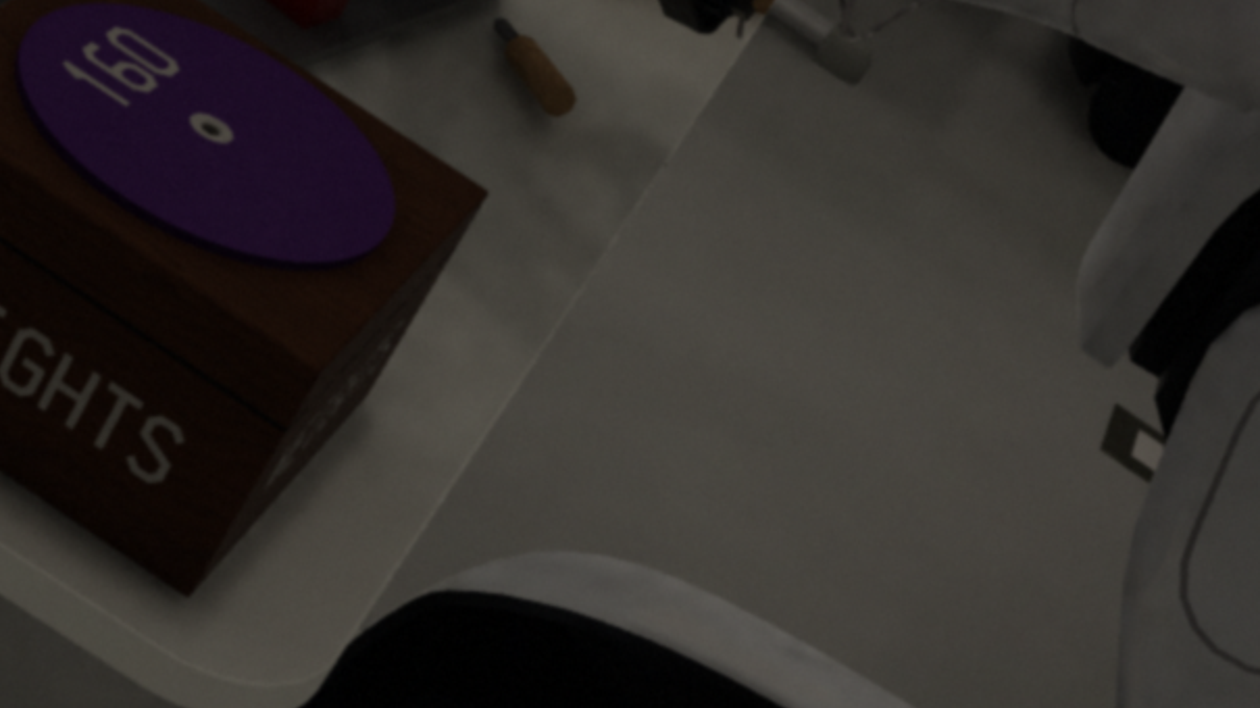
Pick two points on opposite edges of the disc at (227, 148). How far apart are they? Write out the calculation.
True span: about 13.9 cm
Endpoints: (21, 45), (389, 229)
Span in pixels = sqrt((389 - 21)^2 + (229 - 45)^2) = 411 px
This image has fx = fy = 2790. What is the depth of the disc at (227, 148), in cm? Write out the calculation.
Distance = focal length * true span / span in pixels = 2790 * 13.9 / 411 = 94.4 cm
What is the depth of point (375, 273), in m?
0.940
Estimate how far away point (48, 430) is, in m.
0.918
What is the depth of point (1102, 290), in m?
1.263
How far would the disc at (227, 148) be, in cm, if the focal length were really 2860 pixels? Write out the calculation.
Distance = focal length * true span / span in pixels = 2860 * 13.9 / 411 = 96.7 cm
